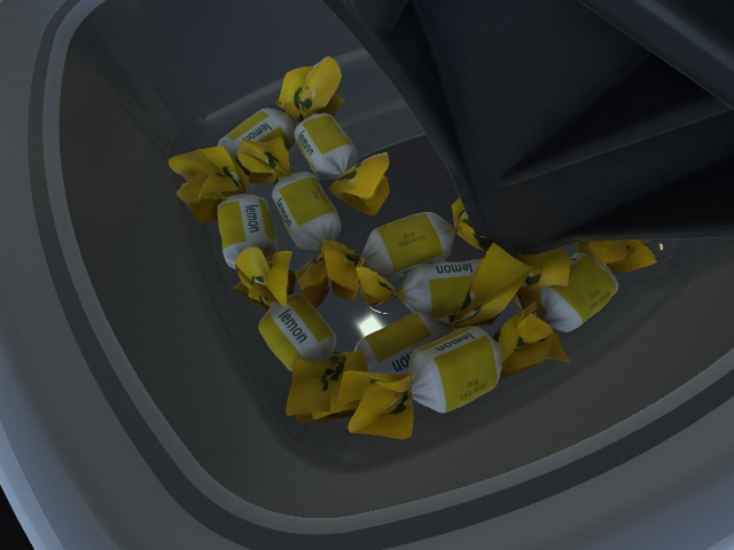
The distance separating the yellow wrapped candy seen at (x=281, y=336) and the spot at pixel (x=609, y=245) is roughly 0.088 m.
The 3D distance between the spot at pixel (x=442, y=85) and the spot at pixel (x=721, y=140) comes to 0.043 m.
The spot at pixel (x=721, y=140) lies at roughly 0.059 m from the camera.
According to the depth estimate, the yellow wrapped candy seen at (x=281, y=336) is 0.102 m from the camera.
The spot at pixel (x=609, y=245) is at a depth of 0.106 m.
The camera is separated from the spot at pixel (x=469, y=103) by 0.072 m.
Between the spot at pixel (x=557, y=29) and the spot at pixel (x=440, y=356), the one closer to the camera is the spot at pixel (x=557, y=29).
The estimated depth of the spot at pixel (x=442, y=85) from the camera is 0.070 m.
